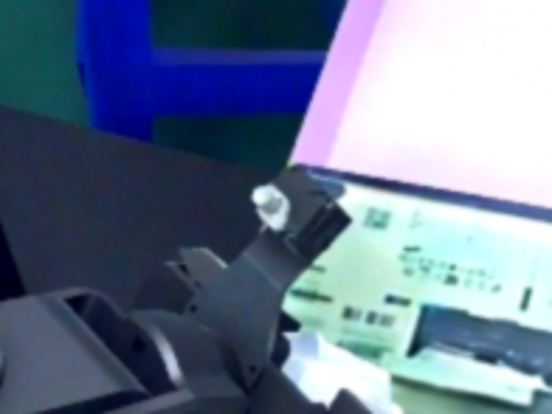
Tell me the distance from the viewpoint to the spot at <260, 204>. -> ~0.669 m
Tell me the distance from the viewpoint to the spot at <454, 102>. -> ~1.059 m
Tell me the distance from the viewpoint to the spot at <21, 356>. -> ~0.628 m
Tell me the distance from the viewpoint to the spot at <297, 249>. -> ~0.680 m
